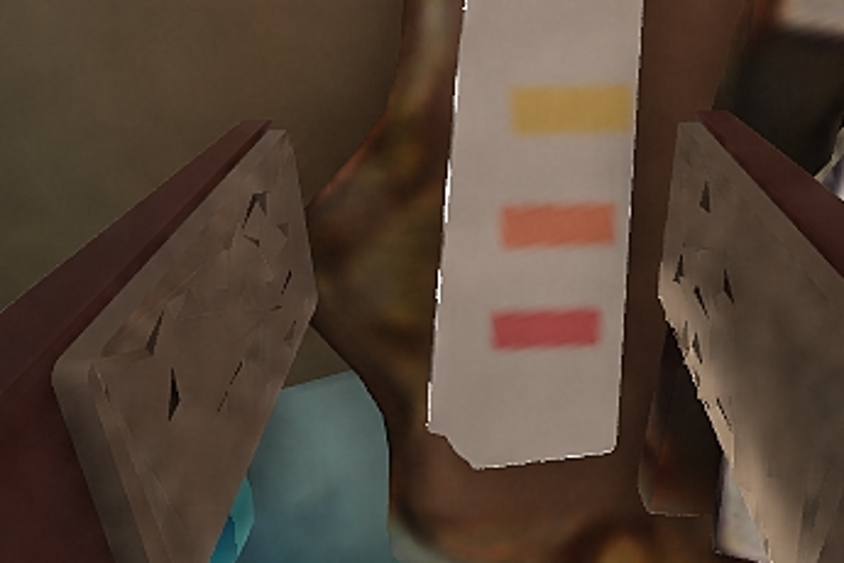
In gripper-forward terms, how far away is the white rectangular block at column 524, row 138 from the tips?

1.3 centimeters

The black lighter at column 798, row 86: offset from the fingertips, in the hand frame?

Right by 4.4 centimeters, up by 0.8 centimeters and forward by 2.4 centimeters

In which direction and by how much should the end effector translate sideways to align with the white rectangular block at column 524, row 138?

Right by 0.5 centimeters

